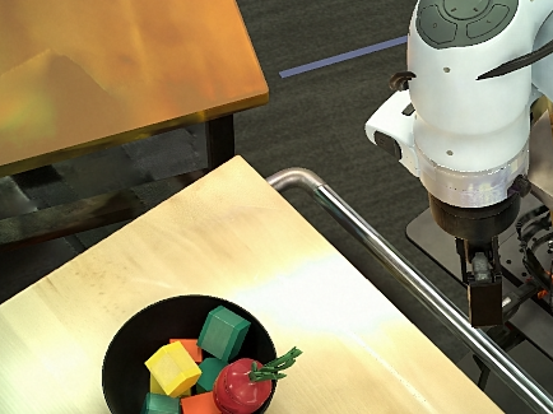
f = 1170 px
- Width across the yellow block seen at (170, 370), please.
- around 1.6 inches
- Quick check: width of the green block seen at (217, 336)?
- around 1.7 inches
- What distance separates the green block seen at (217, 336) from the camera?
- around 46.0 inches
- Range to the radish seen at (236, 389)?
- around 43.6 inches
